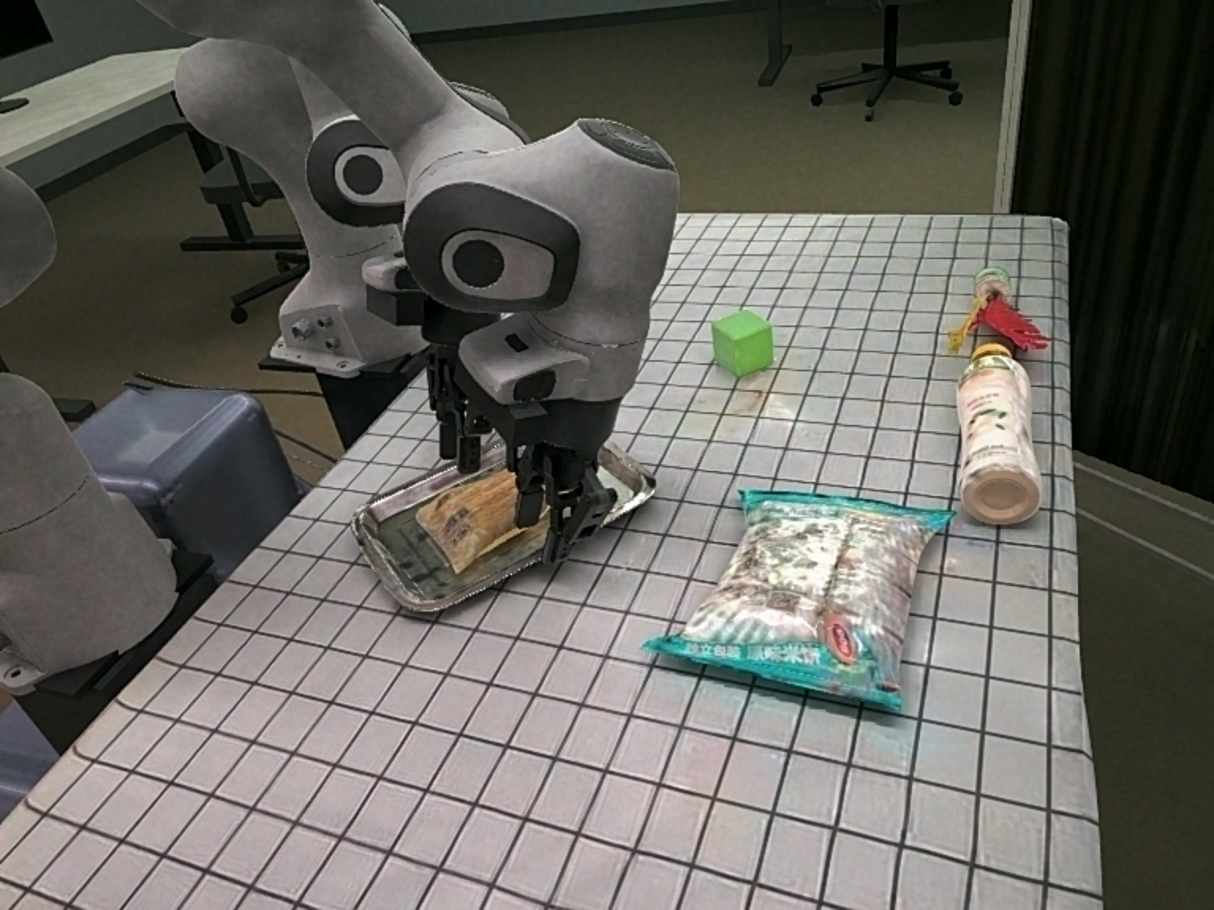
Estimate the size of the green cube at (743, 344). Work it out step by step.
Real span ~ 7.0 cm
Edges: (740, 311), (746, 374)
Span in pixels = sqrt((746 - 740)**2 + (374 - 311)**2) = 63 px
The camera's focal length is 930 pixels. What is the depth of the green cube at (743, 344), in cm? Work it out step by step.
Distance from the camera = focal length * real span / span in pixels = 930 * 7.0 / 63 = 103.3 cm
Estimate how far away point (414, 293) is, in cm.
82.3
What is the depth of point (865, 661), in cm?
63.2
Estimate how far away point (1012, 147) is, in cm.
151.9
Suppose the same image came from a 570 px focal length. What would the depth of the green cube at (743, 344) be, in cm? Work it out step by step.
Distance from the camera = focal length * real span / span in pixels = 570 * 7.0 / 63 = 63.3 cm
